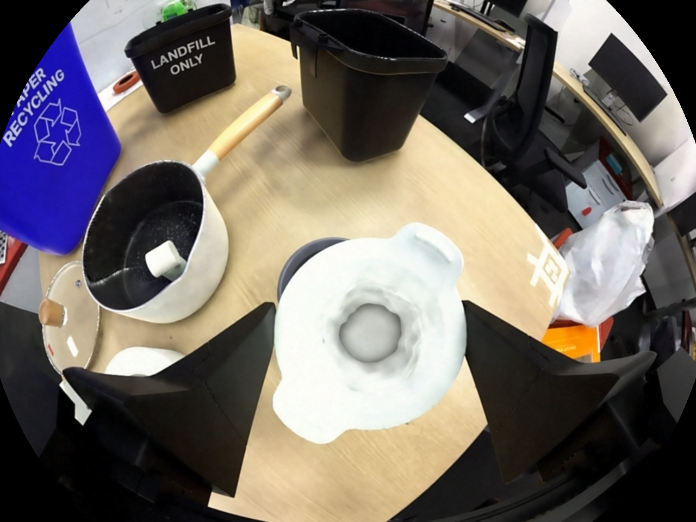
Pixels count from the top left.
What depth would a depth sensor at the camera report for the black landfill bin at [171, 68]? (in centimeters) A rough figure will do. Leave out the unit. Answer: 26
What depth would a depth sensor at the camera report for the white plastic bag at [618, 247]? (in centimeters) A rough figure will do. Leave out the unit. Answer: 31
What depth would a depth sensor at the camera report for the marshmallow at [163, 263]? (in centimeters) A rough figure will do. Leave out the unit. Answer: 20
What depth would a depth sensor at the camera report for the white round container at [397, 293]? (in centimeters) A rough figure will do. Leave out the unit. Answer: 13
What depth would a depth sensor at the camera report for the white saucepan at [163, 190]? (in centimeters) A rough figure will do. Leave out the unit. Answer: 25
What depth would a depth sensor at the camera report for the point at [92, 247]? (in centimeters) A rough figure will do. Leave out the unit. Answer: 18
What's the range from the camera to the point at [507, 118]? (in centimeters) A rough figure will do. Leave out the unit. Answer: 86
Depth order question: does the point at [209, 71] come after the point at [231, 381] going away from the camera? Answer yes or no. Answer: yes
